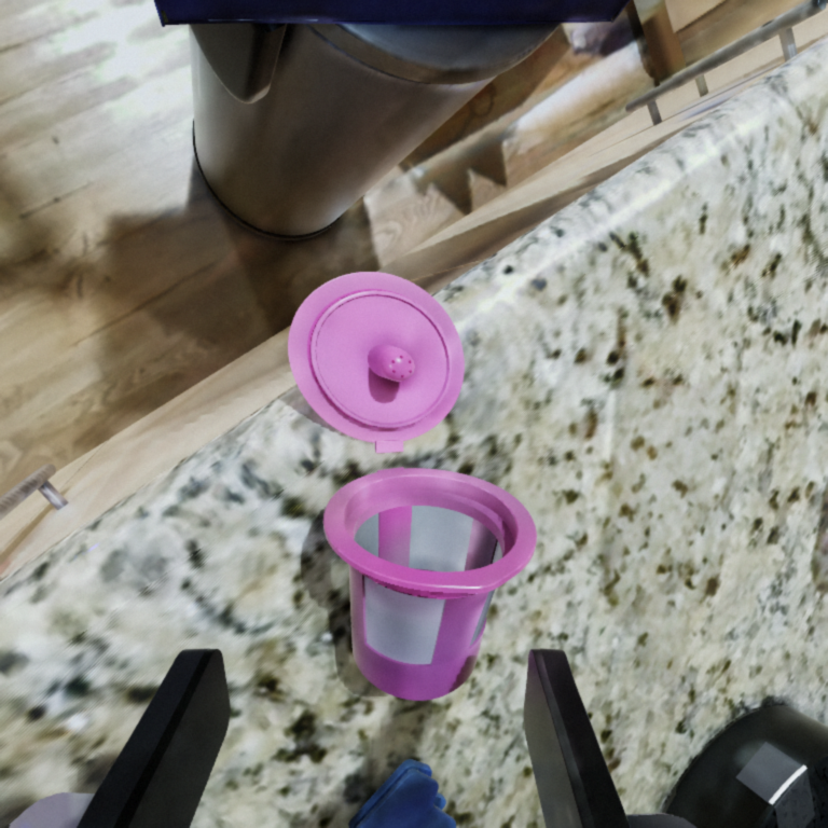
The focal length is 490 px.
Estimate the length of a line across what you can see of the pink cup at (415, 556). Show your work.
True size ~ 5.8 cm
Edges: (358, 668), (459, 473)
Apparent size = sqrt((459 - 358)**2 + (668 - 473)**2) = 220 px
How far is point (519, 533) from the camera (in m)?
0.119
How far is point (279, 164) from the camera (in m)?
0.572
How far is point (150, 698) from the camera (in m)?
0.130
